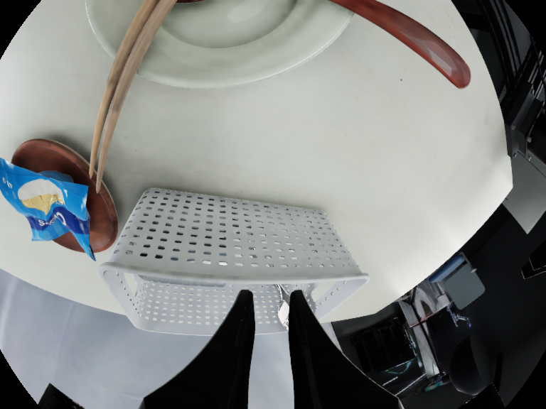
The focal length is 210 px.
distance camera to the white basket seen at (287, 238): 17.4 cm
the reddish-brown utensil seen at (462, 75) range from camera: 6.0 cm
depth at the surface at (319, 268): 15.8 cm
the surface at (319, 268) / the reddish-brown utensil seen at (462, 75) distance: 16.0 cm
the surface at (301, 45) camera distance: 7.9 cm
